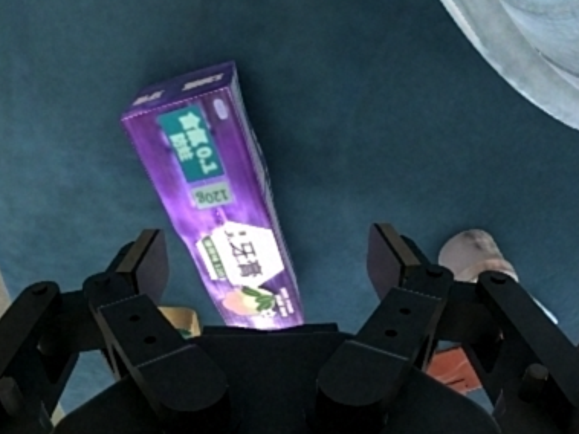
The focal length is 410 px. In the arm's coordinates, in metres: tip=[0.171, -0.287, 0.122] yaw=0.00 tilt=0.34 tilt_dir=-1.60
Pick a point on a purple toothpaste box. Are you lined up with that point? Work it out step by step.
Purple toothpaste box: pixel (234, 191)
Going straight down, the gripper lands at: (265, 126)
Gap right in the picture ≈ -0.017 m
Gap up in the picture ≈ -0.017 m
Picture right, in the arm's axes = (cos(yaw), sin(yaw)) = (cos(0.00), sin(0.00)) = (1.000, 0.000)
Picture up, in the arm's axes = (-sin(yaw), cos(yaw)) = (0.000, 1.000)
Move = gap right * picture right + gap up * picture up = -0.017 * (1.000, 0.000) + (-0.017) * (0.000, 1.000) = (-0.017, -0.017) m
Goal = tip + move = (0.171, -0.287) + (-0.017, -0.017) = (0.154, -0.304) m
Distance to move = sqrt((-0.017)^2 + (-0.017)^2) = 0.024 m
Lined up (within 0.02 m)? 0.024 >= 0.02, so no
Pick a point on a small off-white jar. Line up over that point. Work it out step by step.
Small off-white jar: pixel (463, 246)
Going straight down, the gripper lands at: (265, 126)
Gap right in the picture ≈ 0.143 m
Gap up in the picture ≈ -0.087 m
Picture right, in the arm's axes = (cos(yaw), sin(yaw)) = (cos(0.00), sin(0.00)) = (1.000, 0.000)
Picture up, in the arm's axes = (-sin(yaw), cos(yaw)) = (0.000, 1.000)
Move = gap right * picture right + gap up * picture up = 0.143 * (1.000, 0.000) + (-0.087) * (0.000, 1.000) = (0.143, -0.087) m
Goal = tip + move = (0.171, -0.287) + (0.143, -0.087) = (0.314, -0.374) m
Distance to move = sqrt(0.143^2 + (-0.087)^2) = 0.167 m
Lined up before moving (within 0.02 m)? 0.167 >= 0.02, so no
